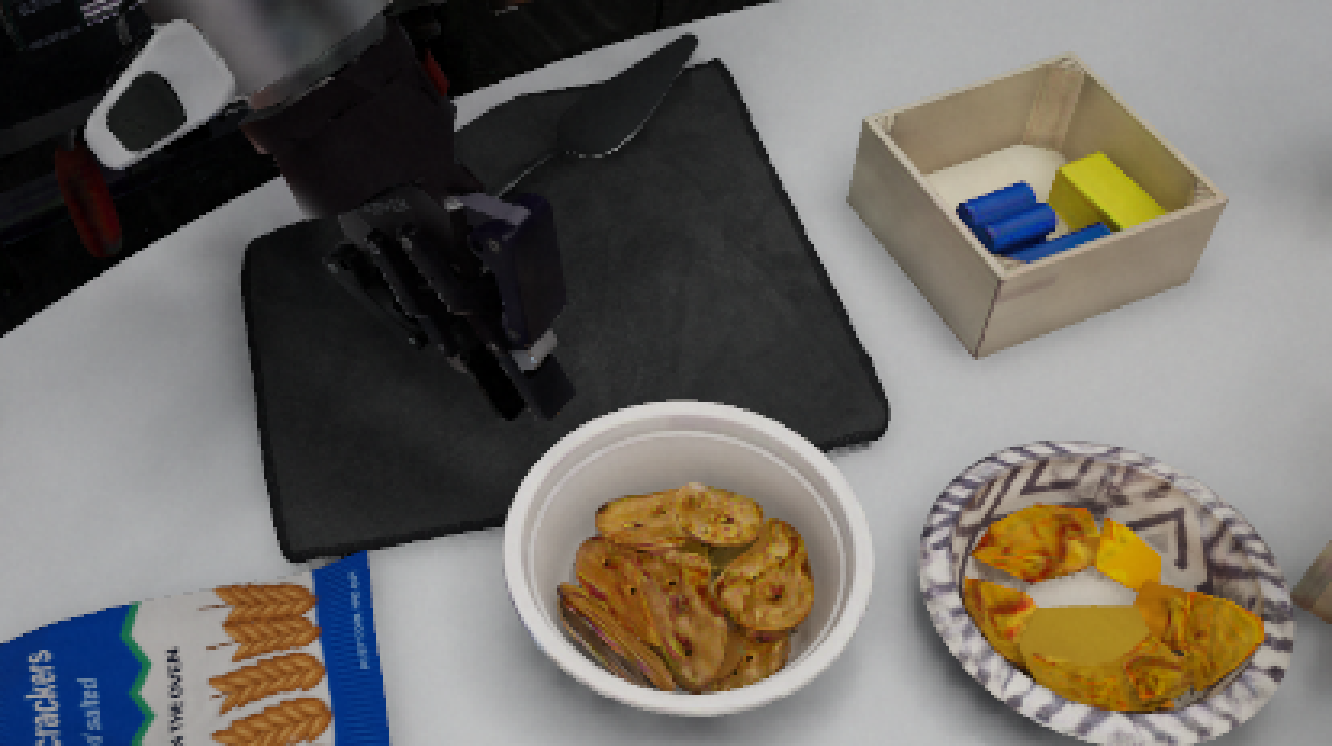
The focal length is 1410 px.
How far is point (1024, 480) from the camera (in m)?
0.64
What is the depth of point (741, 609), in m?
0.60
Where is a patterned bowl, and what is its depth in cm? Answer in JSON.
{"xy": [1233, 557], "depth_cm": 61.2}
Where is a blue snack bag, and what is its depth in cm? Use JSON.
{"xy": [223, 728], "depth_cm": 59.1}
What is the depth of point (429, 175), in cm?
53.7
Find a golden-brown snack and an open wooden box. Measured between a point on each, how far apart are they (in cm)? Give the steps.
Golden-brown snack: at (793, 609), depth ≈ 59.8 cm
Open wooden box: at (960, 123), depth ≈ 77.8 cm
Gap in the image plane ≈ 28.0 cm
Depth gap = 77.8 - 59.8 = 18.0 cm
Total distance = √(gap in the image plane² + depth gap²) = √(28.0² + 18.0²) = 33.3 cm
